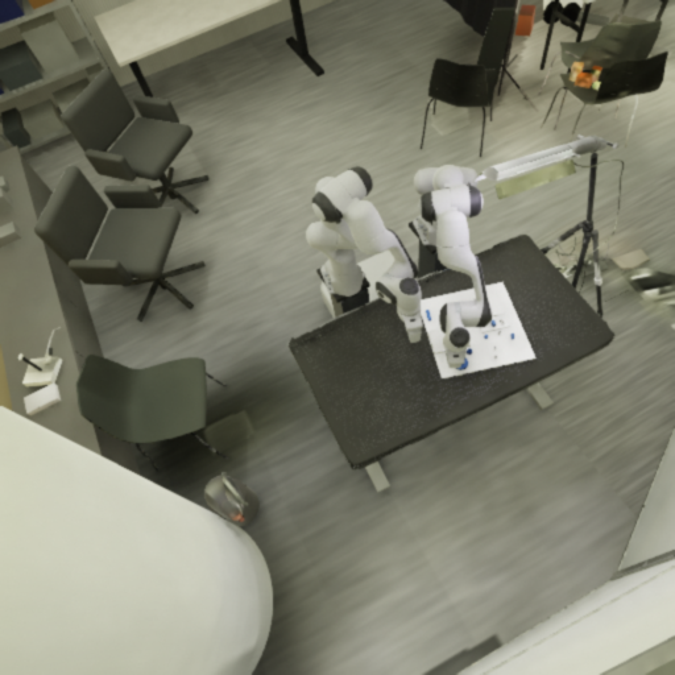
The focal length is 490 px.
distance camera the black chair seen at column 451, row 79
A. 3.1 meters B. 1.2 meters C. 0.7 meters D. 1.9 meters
A
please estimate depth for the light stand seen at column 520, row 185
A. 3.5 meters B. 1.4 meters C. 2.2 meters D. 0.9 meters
B
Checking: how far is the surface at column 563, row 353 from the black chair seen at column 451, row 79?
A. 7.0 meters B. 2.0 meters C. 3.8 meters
B
